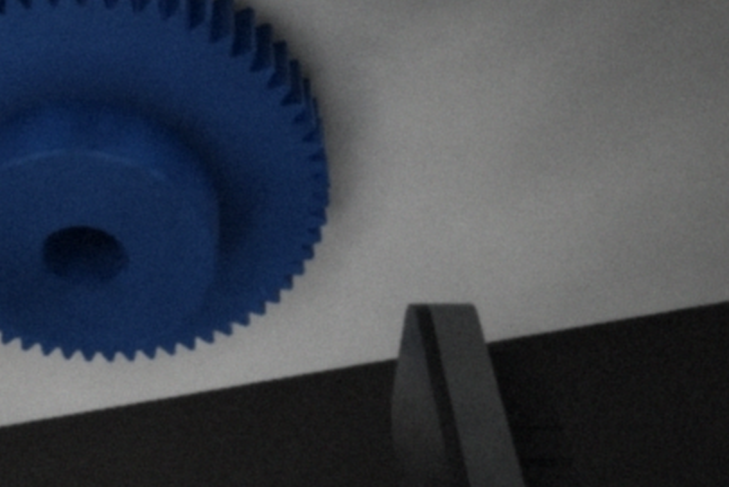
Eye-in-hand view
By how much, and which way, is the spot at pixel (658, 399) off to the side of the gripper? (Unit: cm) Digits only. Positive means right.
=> 8.6
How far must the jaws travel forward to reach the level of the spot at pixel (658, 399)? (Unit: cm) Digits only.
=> 4.5
